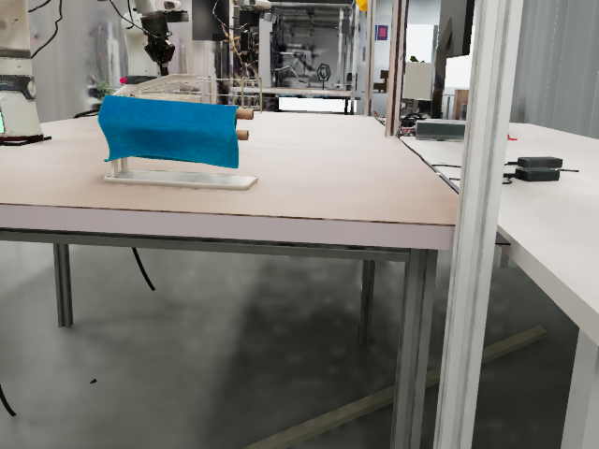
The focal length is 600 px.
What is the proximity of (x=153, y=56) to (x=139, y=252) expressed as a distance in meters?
1.44

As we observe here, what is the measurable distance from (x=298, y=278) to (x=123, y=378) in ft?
3.65

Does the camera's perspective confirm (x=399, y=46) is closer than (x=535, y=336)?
Yes

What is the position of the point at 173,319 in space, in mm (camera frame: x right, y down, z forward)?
(-472, 356, 2245)

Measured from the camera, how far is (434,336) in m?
2.18

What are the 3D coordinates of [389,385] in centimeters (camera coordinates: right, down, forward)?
(27.4, 48.9, 181.3)

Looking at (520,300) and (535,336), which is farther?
(520,300)

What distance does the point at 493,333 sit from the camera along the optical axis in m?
2.22

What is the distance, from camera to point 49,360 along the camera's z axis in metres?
1.89

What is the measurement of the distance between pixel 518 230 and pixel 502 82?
198mm

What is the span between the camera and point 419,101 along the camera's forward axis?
2.57m

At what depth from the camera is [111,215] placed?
79.8 centimetres

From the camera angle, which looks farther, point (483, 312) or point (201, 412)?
point (201, 412)

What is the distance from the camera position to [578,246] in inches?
27.24

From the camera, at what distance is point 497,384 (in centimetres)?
184.2

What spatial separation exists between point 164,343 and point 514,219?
4.900 feet

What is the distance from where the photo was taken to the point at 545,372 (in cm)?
193.1
